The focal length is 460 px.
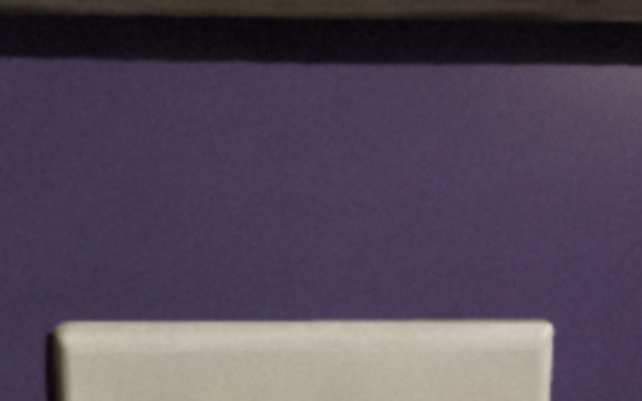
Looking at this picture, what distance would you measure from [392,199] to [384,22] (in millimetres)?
43

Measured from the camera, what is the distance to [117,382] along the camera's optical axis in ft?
0.347

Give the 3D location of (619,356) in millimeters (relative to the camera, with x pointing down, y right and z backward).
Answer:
(42, 78, -119)

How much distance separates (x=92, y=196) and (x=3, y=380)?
0.053 meters

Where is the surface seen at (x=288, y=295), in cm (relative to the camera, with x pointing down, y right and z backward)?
(2.5, -0.9, -11.4)

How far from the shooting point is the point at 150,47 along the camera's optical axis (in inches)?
4.42

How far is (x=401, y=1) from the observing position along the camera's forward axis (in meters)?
0.108

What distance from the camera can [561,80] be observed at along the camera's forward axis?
118mm

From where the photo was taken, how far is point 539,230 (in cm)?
11.8

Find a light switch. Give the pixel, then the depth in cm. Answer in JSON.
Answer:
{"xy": [348, 382], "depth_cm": 10.9}

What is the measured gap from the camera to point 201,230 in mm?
113

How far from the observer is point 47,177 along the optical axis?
0.364 feet

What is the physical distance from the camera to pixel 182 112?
11.3 centimetres
